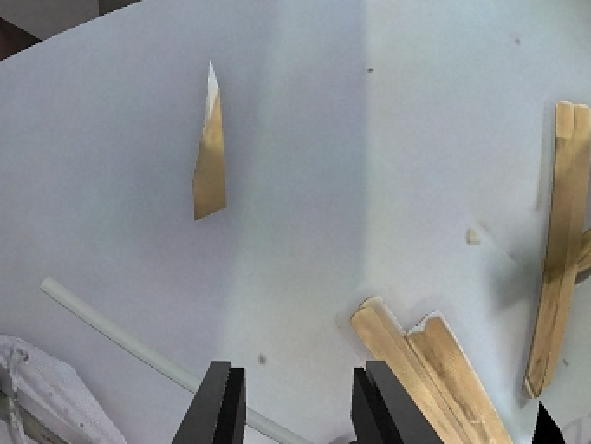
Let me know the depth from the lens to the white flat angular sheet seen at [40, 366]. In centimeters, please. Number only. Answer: 18.5
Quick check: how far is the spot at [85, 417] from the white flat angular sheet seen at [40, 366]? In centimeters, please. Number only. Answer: 3.2
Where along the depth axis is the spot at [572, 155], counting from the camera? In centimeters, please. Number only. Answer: 18.3
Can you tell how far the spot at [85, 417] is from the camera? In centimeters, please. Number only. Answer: 18.8
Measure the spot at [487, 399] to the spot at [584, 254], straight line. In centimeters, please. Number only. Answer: 8.5
